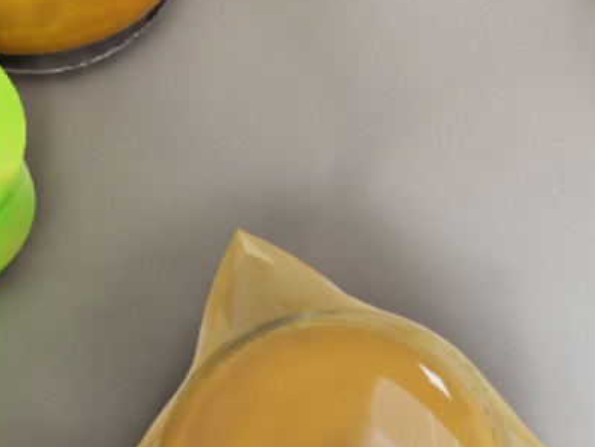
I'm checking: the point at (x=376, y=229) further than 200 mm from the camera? Yes.
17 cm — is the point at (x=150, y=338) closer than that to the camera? No.
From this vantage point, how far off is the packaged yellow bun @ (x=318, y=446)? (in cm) Roughly 20.6 cm.
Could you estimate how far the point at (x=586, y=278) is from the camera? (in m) Roughly 0.261 m.
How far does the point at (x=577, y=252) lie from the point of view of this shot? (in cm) Roughly 26.5 cm.
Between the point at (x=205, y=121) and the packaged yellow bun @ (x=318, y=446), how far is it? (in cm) Roughly 12.2 cm.
